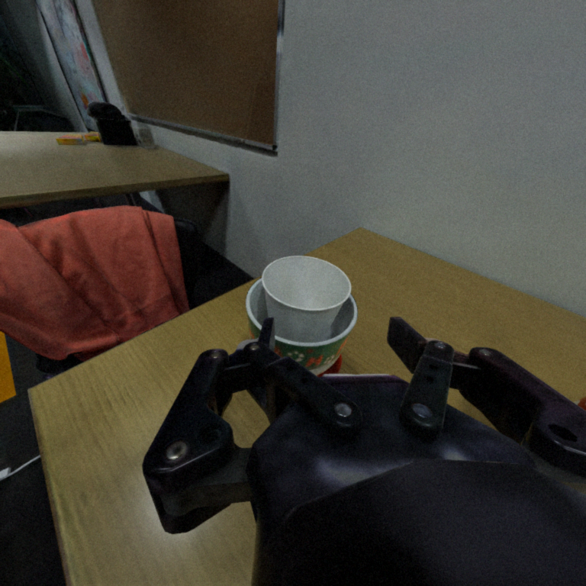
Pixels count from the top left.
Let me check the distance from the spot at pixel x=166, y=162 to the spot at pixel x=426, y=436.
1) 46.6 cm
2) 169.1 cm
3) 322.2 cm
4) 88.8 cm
2)
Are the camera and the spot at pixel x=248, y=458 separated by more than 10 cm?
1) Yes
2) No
2)
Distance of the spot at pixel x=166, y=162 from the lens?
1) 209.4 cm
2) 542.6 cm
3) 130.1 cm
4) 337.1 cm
3)
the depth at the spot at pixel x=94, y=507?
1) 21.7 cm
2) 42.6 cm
1)
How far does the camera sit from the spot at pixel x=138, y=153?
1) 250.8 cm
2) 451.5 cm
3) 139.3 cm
3)
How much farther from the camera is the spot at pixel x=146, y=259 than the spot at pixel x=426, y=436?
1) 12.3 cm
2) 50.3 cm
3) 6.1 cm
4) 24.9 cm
2)
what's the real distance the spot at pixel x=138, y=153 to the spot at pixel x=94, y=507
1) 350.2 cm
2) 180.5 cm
2)
